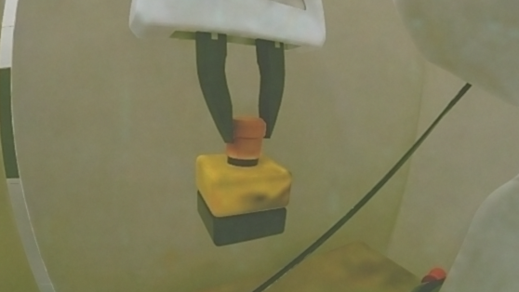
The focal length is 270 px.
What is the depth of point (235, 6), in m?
0.20
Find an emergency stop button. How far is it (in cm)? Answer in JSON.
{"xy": [236, 196], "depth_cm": 21.7}
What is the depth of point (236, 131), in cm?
22.7
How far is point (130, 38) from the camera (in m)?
0.32
